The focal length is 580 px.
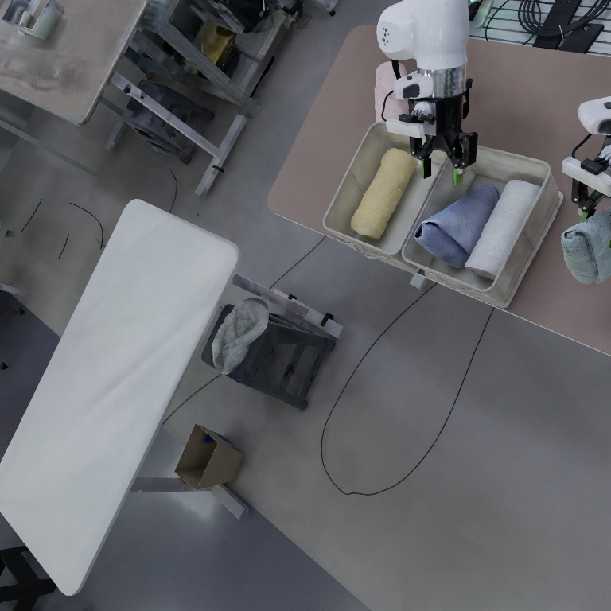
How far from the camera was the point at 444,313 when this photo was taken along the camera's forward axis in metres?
2.253

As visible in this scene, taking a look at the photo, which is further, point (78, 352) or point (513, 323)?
point (513, 323)

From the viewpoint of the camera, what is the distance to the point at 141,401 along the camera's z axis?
5.742ft

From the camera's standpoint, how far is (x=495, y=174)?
1.307m

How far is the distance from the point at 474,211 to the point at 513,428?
1053 millimetres

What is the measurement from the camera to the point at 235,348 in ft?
7.047

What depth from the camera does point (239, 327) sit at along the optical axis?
2.161 m

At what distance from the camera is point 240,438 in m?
2.591

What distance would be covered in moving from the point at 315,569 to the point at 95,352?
119.1 centimetres

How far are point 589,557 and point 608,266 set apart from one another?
4.213 ft

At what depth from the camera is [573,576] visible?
181.8cm

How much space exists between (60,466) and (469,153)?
156.5 centimetres

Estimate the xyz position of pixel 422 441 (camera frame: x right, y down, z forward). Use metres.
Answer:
(0.440, 0.509, 2.169)

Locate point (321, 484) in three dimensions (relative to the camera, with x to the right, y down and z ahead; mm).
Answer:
(63, 721, 2336)

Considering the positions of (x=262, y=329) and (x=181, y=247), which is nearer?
(x=181, y=247)

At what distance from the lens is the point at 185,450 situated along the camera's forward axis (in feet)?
7.934

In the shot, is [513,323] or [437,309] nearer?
[513,323]
